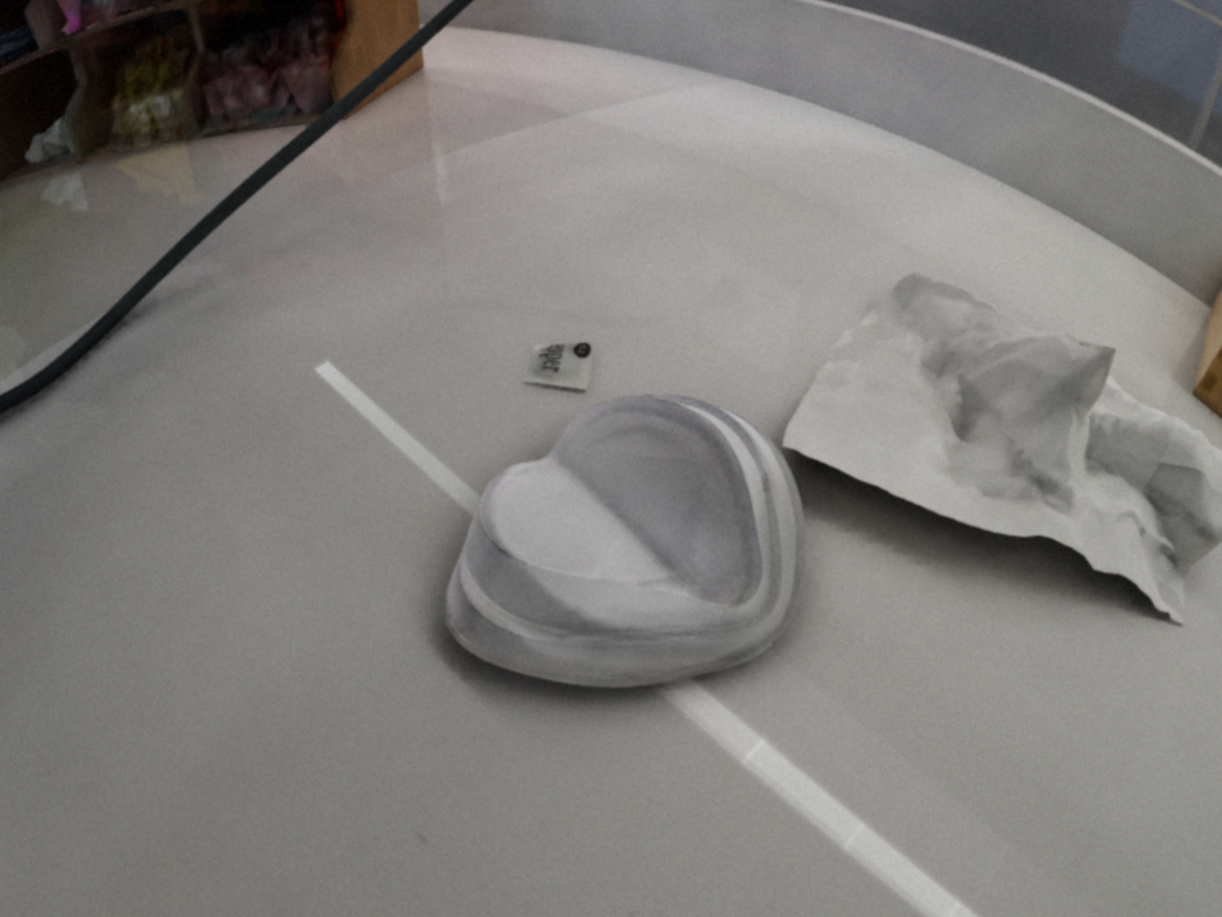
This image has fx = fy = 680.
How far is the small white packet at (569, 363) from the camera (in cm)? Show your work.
Physical span ≈ 2.3 cm
Edges: (530, 359), (591, 366)
Span in the image = √((591 - 530)² + (366 - 359)²) = 61 px
Depth = focal length × physical span / span in the image = 680 × 2.3 / 61 = 25.6 cm
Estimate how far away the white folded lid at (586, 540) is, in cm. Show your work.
Physical span ≈ 8.8 cm
Edges: (466, 540), (805, 540)
Span in the image = 805 - 466 = 339 px
Depth = focal length × physical span / span in the image = 680 × 8.8 / 339 = 17.7 cm
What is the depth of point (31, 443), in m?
0.227
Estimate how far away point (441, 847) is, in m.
0.140
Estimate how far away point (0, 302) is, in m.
0.317
